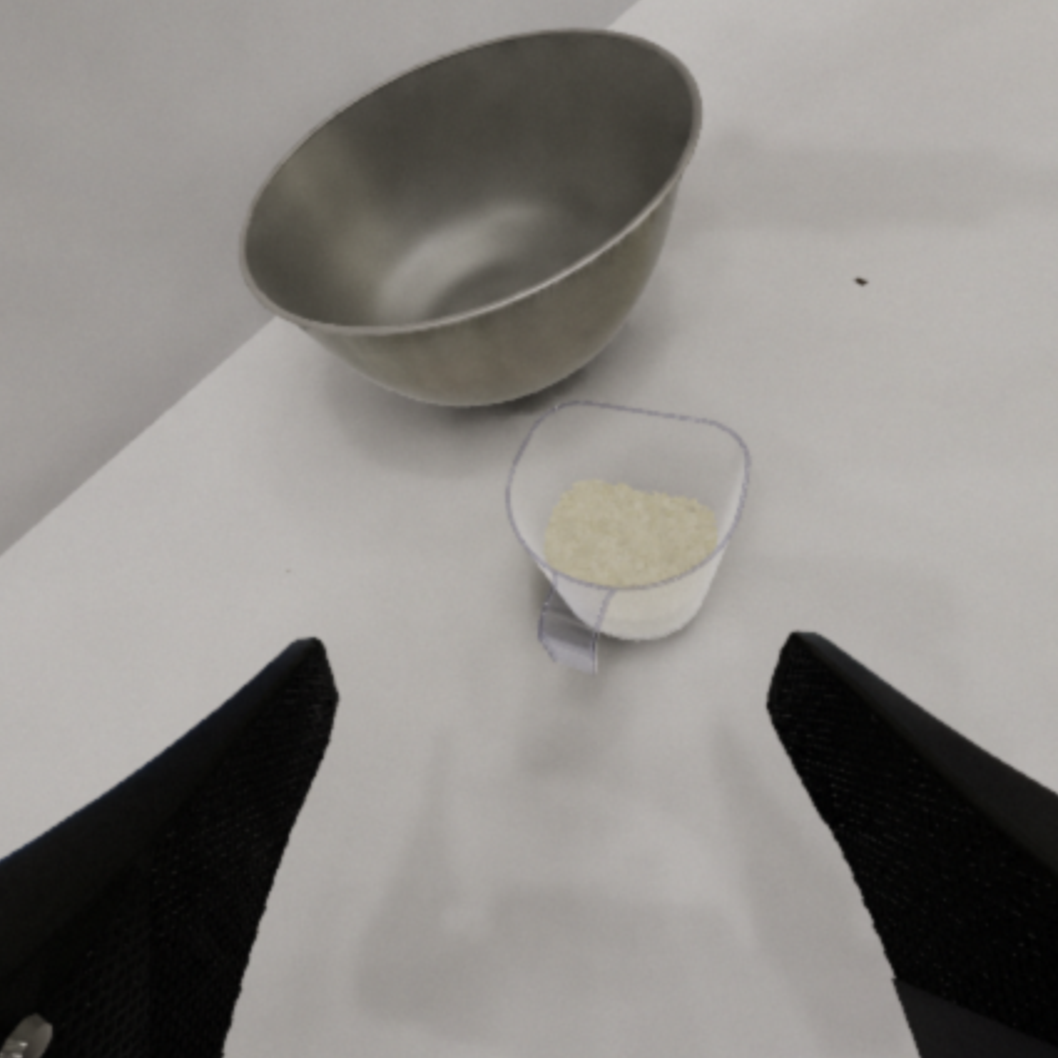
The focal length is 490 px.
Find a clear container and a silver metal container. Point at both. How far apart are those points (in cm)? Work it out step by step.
Clear container: at (648, 466), depth ~ 17.7 cm
Silver metal container: at (421, 255), depth ~ 32.4 cm
Offset in the image plane ~ 19.9 cm
Depth offset = 32.4 - 17.7 = 14.7 cm
Straight-line distance = sqrt(offset in the image plane**2 + depth offset**2) = sqrt(19.9**2 + 14.7**2) = 24.7 cm
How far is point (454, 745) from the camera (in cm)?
20.0
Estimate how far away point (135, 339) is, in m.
0.31
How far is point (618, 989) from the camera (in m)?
0.16
